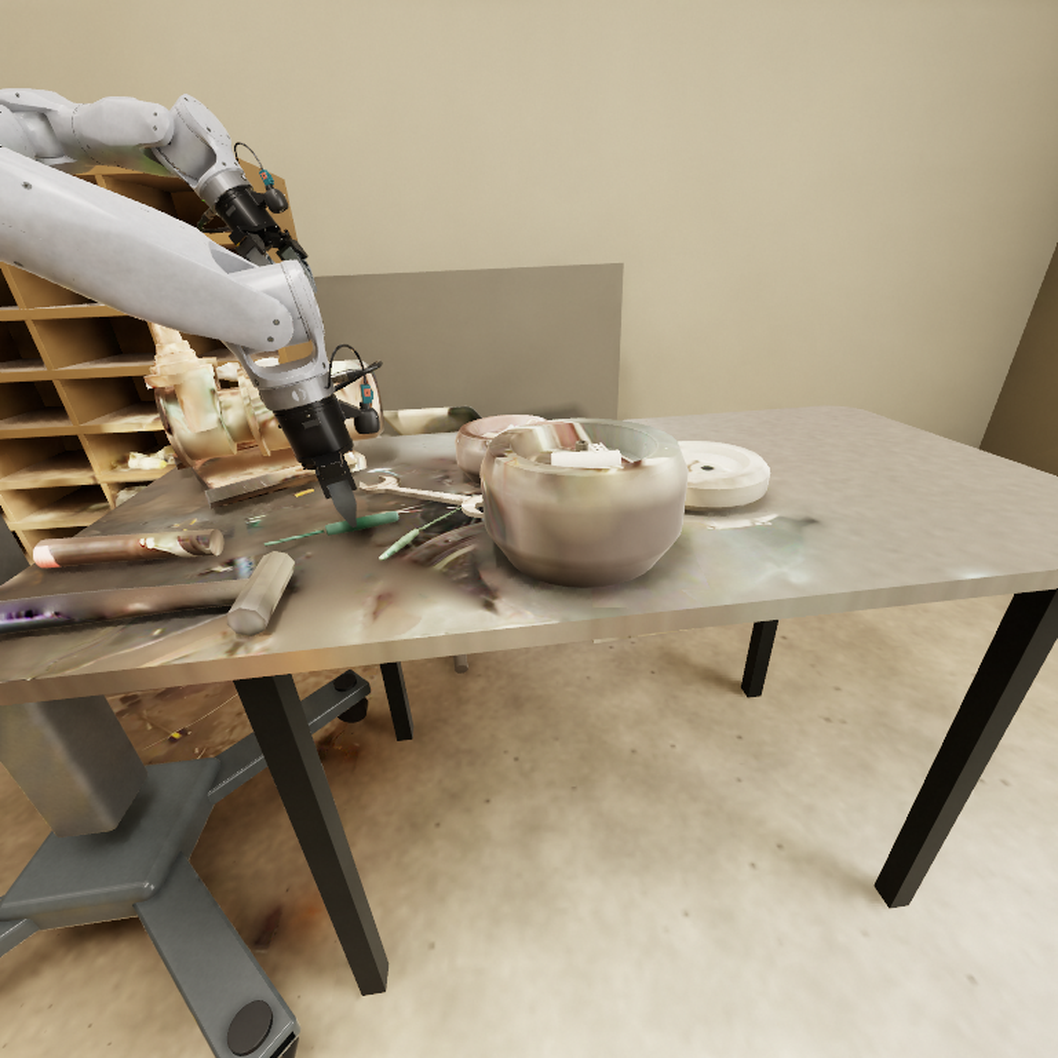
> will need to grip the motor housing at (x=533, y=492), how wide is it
20.4 centimetres
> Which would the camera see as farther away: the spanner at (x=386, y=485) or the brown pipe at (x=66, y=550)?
the spanner
